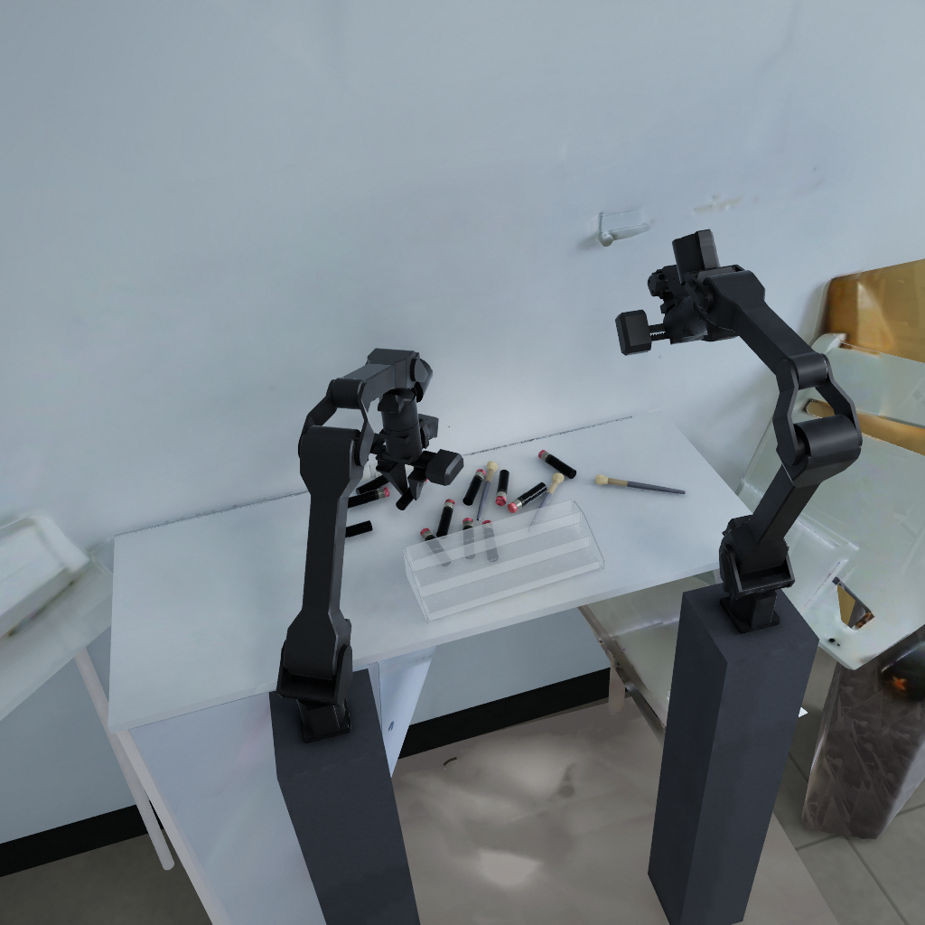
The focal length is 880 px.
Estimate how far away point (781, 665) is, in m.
1.248
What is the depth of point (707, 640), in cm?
126.4
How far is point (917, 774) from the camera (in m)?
1.823
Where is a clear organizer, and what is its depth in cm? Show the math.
Position in the image: (541, 547)
Endpoints: (411, 587), (591, 531)
Size in pixels = √((591 - 411)² + (587 - 531)²) = 189 px
Real size ≈ 29.8 cm
Depth = focal length · real size / size in pixels = 880 · 29.8 / 189 = 138.8 cm
